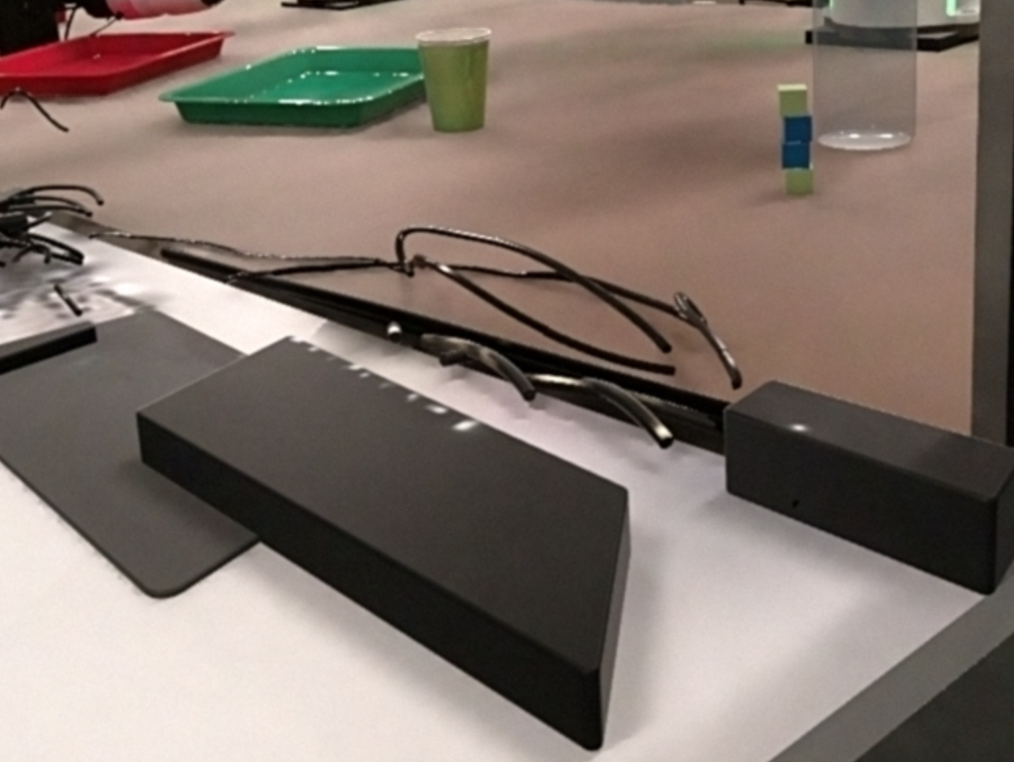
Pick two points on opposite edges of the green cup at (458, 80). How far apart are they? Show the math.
True size ≈ 6.0 cm
Edges: (423, 80), (486, 80)
Size in the image = 486 − 423 = 63 px
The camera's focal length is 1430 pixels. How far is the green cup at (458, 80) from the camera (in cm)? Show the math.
Distance = focal length × true size ÷ size in the image = 1430 × 6.0 ÷ 63 = 136.2 cm
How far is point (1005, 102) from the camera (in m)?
0.55
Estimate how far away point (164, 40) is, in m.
2.02
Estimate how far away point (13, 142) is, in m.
1.51
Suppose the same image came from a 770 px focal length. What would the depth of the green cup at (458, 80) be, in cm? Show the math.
Distance = focal length × true size ÷ size in the image = 770 × 6.0 ÷ 63 = 73.3 cm
